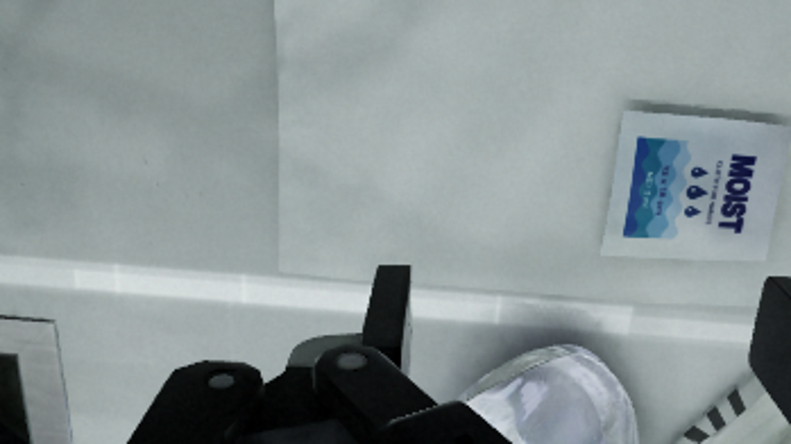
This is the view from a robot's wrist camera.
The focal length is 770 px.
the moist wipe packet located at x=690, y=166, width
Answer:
5.8 centimetres.
